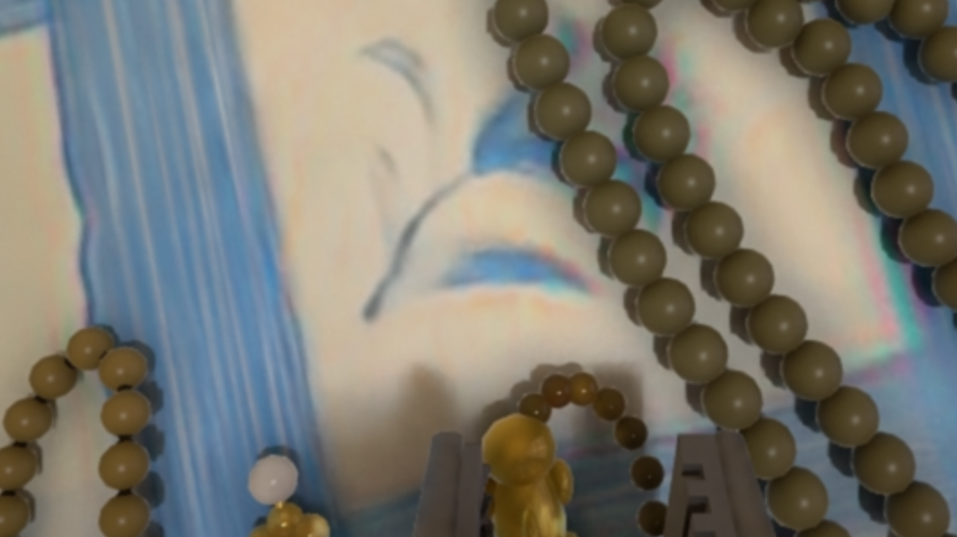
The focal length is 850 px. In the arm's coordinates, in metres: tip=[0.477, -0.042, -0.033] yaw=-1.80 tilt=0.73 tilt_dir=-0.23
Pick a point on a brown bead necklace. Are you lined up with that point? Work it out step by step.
Brown bead necklace: pixel (97, 353)
Where the gripper would land, going straight down: (572, 455)
Error right in the image ~ -0.068 m
Error up in the image ~ 0.016 m
Image right, in the arm's axes = (cos(yaw), sin(yaw)) = (cos(-1.80), sin(-1.80)) = (-0.227, -0.974)
Image up, in the arm's axes = (-sin(yaw), cos(yaw)) = (0.974, -0.227)
Move = error right * image right + error up * image up = -0.068 * (-0.227, -0.974) + 0.016 * (0.974, -0.227) = (0.031, 0.063) m
New position = tip + move = (0.477, -0.042) + (0.031, 0.063) = (0.508, 0.021) m
Distance to move = sqrt(0.031**2 + 0.063**2) = 0.070 m
Lined up (within 0.02 m)? 0.070 >= 0.02, so no
